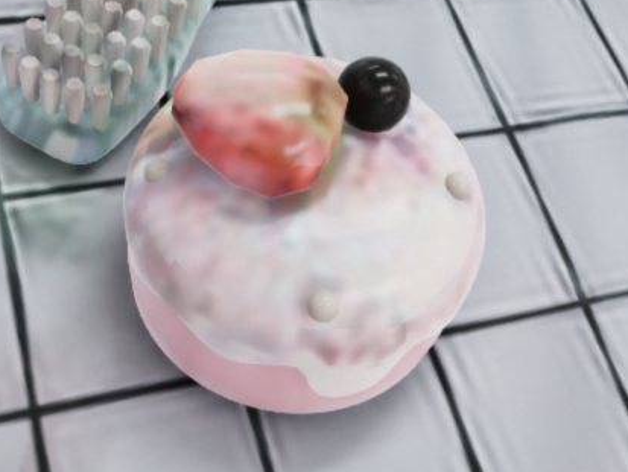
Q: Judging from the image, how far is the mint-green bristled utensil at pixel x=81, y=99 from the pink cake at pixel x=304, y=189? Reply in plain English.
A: Straight-line distance, the mint-green bristled utensil at pixel x=81, y=99 to the pink cake at pixel x=304, y=189: 0.059 m.
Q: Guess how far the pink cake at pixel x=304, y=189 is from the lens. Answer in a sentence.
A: The pink cake at pixel x=304, y=189 lies at roughly 0.196 m from the camera.
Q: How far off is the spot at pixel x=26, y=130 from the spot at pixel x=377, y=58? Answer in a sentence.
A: The Euclidean distance from the spot at pixel x=377, y=58 to the spot at pixel x=26, y=130 measures 0.077 m.
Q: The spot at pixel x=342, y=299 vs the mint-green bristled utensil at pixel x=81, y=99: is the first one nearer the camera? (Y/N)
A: Y
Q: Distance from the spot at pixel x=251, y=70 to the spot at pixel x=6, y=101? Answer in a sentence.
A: distance from the spot at pixel x=6, y=101 to the spot at pixel x=251, y=70 is roughly 0.066 m
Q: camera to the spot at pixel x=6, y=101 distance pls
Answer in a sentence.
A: The distance from the camera to the spot at pixel x=6, y=101 is 0.237 m.
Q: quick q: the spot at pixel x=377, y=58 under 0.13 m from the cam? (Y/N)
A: N
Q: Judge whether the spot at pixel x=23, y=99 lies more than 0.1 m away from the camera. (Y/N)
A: Y
